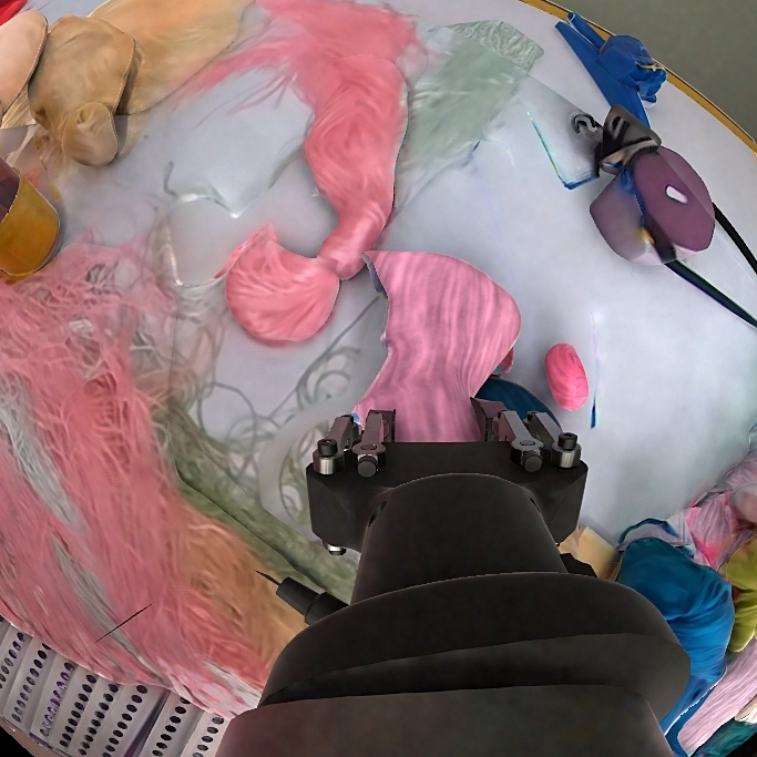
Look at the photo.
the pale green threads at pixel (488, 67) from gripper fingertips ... 42 cm.
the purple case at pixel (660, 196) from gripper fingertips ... 32 cm.
